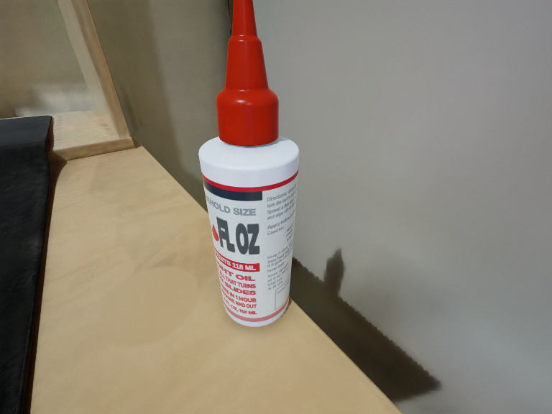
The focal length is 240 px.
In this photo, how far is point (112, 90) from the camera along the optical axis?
12.93 inches

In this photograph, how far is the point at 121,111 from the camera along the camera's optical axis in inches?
13.58

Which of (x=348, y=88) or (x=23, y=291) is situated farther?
(x=348, y=88)

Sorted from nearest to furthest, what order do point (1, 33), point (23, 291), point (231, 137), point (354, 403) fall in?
point (231, 137) → point (354, 403) → point (23, 291) → point (1, 33)

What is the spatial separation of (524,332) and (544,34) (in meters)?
0.38

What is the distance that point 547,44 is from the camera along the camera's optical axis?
248 mm

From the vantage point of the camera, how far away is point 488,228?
0.34 metres

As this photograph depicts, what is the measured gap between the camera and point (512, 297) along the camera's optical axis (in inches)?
13.60

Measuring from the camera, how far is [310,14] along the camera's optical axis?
1.464 ft

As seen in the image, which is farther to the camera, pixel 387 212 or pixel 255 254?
pixel 387 212

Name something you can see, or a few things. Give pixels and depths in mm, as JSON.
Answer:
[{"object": "white bottle", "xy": [232, 186], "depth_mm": 88}]

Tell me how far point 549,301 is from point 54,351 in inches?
20.02

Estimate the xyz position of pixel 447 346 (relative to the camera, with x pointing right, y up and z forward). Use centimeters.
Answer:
(32.0, -26.0, 45.3)

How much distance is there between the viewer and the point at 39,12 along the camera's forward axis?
0.44 metres

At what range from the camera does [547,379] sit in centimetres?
34.6

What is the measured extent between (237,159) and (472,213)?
39.9cm

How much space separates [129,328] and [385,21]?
0.47 meters

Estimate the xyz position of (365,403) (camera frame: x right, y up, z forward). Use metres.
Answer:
(0.041, -0.090, 0.111)
